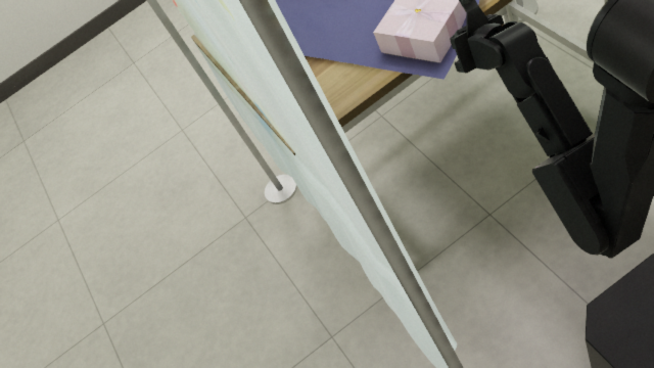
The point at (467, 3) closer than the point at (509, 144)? Yes
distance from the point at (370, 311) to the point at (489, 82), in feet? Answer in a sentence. The point at (489, 82) lies at a distance from the point at (370, 311) of about 3.0 feet.
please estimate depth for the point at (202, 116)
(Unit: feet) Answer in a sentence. Seen from the camera, the point at (202, 116) lies at a depth of 9.9 feet.
